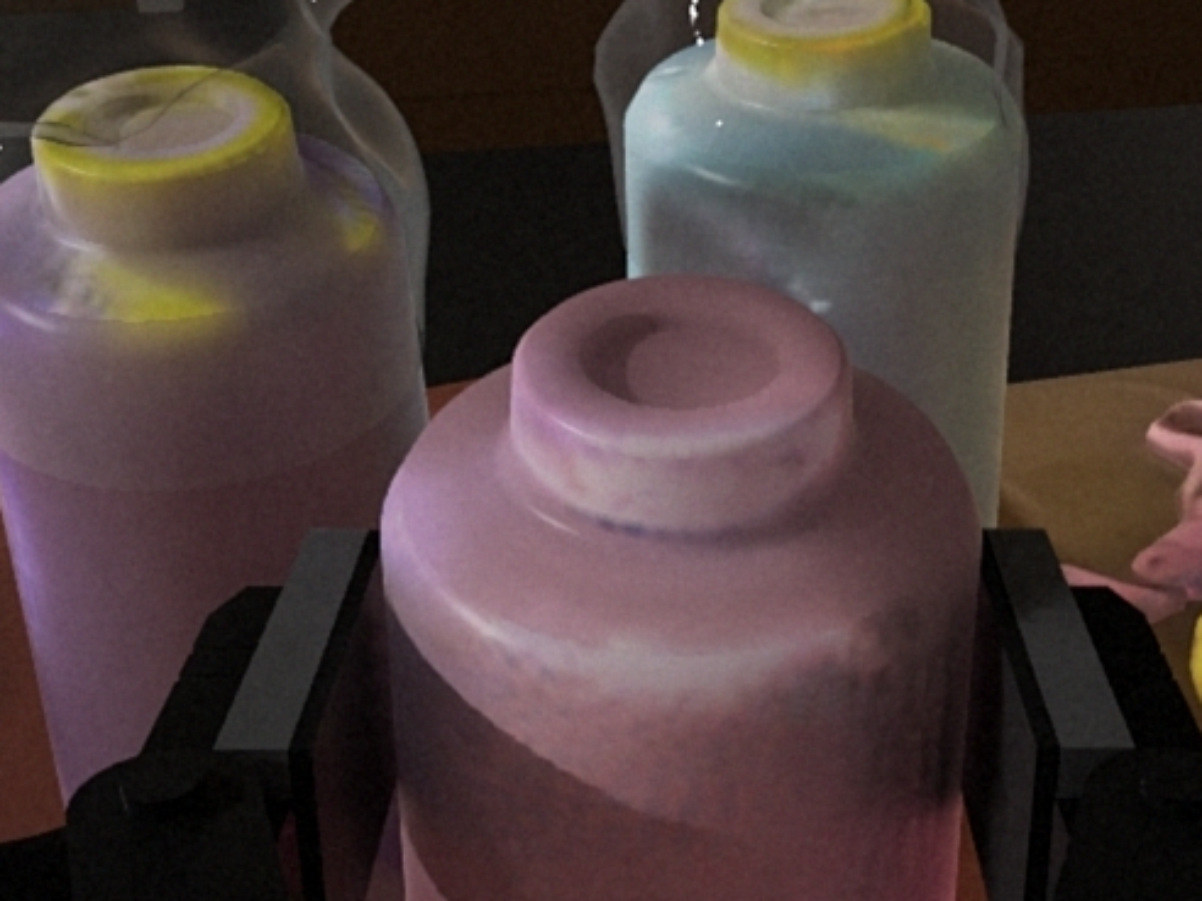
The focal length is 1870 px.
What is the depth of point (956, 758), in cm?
15.4
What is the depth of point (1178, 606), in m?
0.322
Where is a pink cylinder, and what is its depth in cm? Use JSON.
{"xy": [795, 614], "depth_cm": 13.4}
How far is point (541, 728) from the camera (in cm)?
13.5
